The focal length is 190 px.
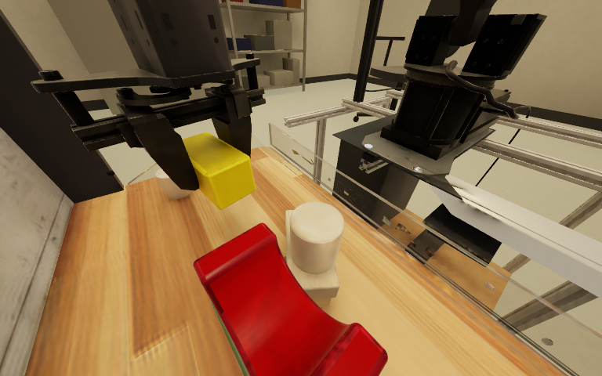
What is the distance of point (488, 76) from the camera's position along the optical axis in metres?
0.193

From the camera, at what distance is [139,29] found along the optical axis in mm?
70

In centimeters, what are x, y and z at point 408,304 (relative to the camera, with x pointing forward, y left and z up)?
(13.9, -7.7, -8.4)

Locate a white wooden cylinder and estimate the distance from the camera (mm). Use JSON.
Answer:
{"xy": [310, 233], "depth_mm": 92}

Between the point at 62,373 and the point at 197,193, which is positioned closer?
the point at 62,373

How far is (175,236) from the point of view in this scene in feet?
0.594

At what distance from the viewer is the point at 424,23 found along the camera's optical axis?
0.225 meters

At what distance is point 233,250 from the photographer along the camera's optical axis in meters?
0.071

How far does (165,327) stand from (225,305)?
0.320 feet

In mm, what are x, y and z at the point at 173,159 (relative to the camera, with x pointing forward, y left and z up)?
(106, 70, 16)

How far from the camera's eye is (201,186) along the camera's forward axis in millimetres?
126

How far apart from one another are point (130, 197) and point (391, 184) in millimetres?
530

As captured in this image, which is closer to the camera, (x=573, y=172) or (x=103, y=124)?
(x=103, y=124)

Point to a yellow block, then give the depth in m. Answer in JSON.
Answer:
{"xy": [225, 170], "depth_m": 0.112}

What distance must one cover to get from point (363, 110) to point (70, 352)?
1.901ft

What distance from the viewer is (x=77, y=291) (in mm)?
142

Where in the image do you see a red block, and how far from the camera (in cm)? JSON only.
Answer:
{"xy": [236, 290], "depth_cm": 7.0}

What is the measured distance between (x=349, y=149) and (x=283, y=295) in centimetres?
49.7

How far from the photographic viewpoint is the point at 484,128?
0.977ft

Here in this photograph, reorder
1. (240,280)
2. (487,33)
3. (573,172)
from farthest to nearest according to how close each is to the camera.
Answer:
(573,172) → (487,33) → (240,280)
